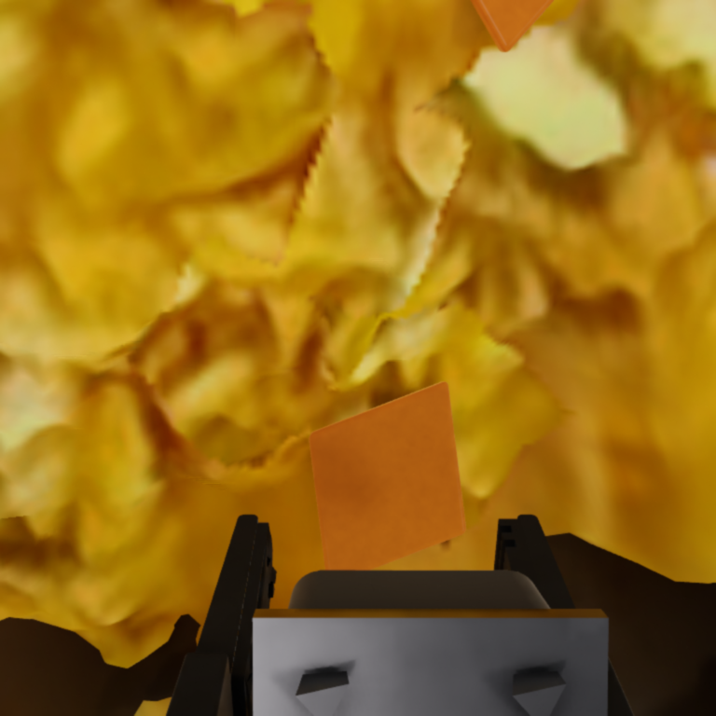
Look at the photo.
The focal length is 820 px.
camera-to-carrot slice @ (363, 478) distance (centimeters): 18.1
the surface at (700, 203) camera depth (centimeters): 16.8
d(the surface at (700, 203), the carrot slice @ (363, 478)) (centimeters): 9.1
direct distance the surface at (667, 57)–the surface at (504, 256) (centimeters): 4.9
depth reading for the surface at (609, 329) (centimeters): 17.3
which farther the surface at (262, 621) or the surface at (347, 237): surface at (347, 237)
